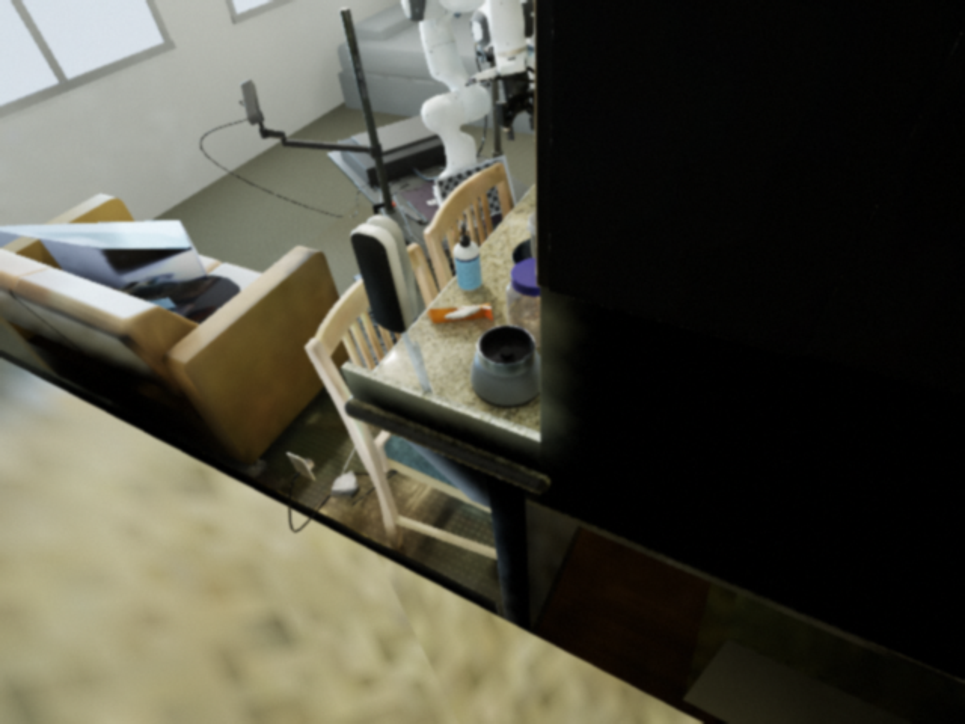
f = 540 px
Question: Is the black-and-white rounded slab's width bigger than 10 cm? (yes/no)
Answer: No

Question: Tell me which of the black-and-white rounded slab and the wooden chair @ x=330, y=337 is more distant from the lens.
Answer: The wooden chair

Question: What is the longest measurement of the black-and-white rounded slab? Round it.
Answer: 21 cm

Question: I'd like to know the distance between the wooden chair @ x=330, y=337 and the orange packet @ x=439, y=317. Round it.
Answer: 27 cm

